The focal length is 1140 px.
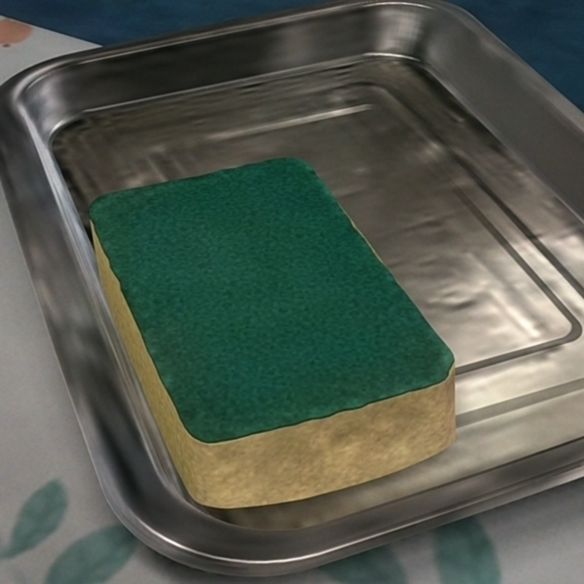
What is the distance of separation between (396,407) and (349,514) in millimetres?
29

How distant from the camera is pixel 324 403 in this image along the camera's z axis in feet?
0.845

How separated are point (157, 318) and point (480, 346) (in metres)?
0.092

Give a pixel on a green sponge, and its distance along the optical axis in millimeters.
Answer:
(293, 372), 266 millimeters

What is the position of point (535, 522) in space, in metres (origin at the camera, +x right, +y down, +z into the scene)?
(0.058, 0.055, 0.271)

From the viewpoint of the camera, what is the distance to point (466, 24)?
43.0 centimetres

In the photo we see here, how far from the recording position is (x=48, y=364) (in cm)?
32.0

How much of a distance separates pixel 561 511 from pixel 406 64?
0.741 ft

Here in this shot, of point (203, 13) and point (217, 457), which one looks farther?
point (203, 13)

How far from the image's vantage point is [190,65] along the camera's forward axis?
431 mm

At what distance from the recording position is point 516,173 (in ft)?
1.262

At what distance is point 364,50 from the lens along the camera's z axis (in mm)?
452

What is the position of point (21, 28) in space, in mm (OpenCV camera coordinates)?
(-116, -113, 489)

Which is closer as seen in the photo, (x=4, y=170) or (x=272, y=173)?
(x=272, y=173)

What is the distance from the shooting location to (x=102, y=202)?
1.062 ft

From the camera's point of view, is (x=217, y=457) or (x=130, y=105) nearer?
(x=217, y=457)

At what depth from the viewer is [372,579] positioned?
259mm

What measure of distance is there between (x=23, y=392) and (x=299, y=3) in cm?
25.8
